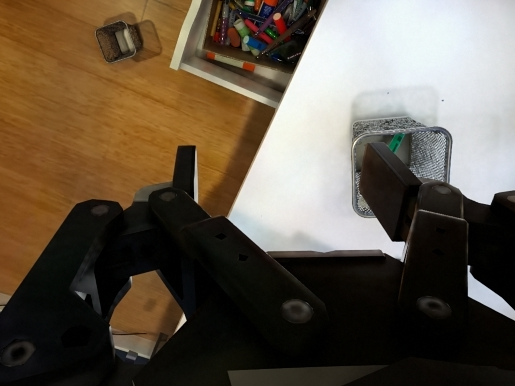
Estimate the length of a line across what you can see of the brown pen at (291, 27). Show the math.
True size ≈ 13.9 cm
Opposite edges: (255, 58), (315, 9)
Size in the image = √((315 - 255)² + (58 - 9)²) = 77 px
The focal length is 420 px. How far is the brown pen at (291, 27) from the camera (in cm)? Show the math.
Depth = focal length × true size / size in the image = 420 × 13.9 / 77 = 75.8 cm
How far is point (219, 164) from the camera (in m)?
1.385
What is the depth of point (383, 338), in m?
0.078
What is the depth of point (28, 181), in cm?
152.3
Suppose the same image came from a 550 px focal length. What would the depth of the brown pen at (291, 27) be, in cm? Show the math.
Depth = focal length × true size / size in the image = 550 × 13.9 / 77 = 99.3 cm
